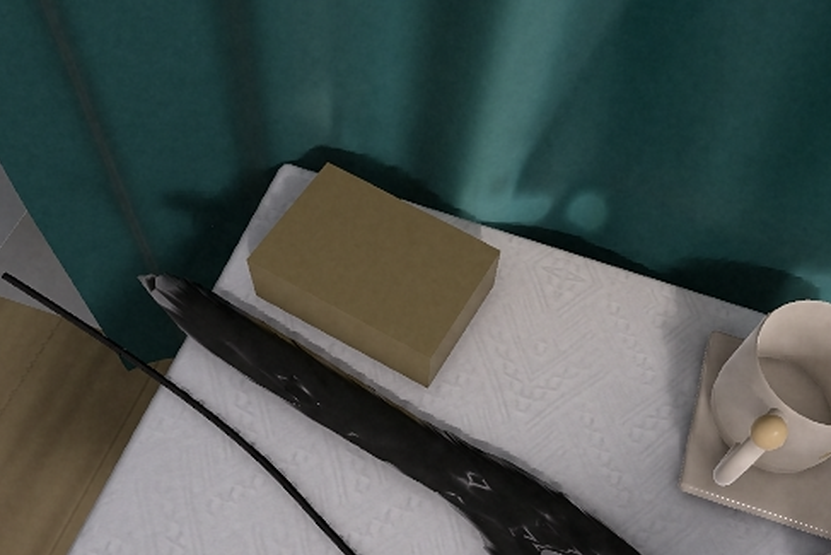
Q: Edge to edge, how wide is the brown cardboard box located at column 430, row 291 in cm? Leave out the unit.
A: 16.7
Q: From this vantage point, how far off is the brown cardboard box located at column 430, row 291 in cm? Leave out the unit.
A: 64.3
